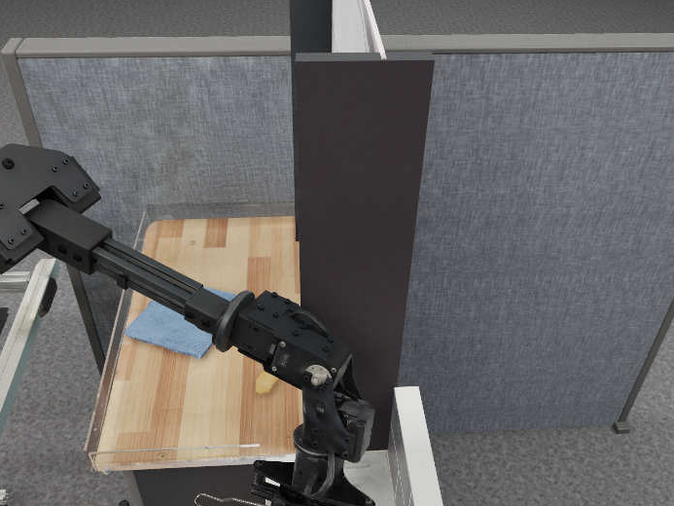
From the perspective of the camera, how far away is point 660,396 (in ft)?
4.937

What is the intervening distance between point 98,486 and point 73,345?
0.392 metres

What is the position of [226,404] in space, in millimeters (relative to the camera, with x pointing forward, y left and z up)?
(726, 118, -160)

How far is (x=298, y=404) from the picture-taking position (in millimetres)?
728

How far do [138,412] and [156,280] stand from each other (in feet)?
0.877

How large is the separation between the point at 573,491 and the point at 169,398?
0.920 meters

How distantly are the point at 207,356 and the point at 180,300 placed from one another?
29.0cm

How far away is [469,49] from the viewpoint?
881mm

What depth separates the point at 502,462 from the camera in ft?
4.487

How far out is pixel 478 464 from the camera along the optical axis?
1.363 metres

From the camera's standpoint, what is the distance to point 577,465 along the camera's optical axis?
4.480 feet

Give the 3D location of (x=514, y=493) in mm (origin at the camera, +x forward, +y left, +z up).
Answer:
(1315, -343, -464)

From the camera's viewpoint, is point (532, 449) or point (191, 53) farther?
point (532, 449)

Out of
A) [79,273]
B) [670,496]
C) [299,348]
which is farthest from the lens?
[670,496]

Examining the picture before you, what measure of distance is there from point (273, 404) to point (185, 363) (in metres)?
0.117

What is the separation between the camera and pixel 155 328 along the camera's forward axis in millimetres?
801

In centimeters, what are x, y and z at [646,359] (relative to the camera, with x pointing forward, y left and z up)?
(130.6, -59.2, -20.4)

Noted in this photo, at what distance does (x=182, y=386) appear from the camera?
74.3 centimetres

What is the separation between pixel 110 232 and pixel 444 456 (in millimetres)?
1028

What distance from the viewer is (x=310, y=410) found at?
482 mm

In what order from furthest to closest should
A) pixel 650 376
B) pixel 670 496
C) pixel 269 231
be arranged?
1. pixel 650 376
2. pixel 670 496
3. pixel 269 231

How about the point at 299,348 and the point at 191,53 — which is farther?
the point at 191,53

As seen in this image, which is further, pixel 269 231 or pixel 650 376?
pixel 650 376
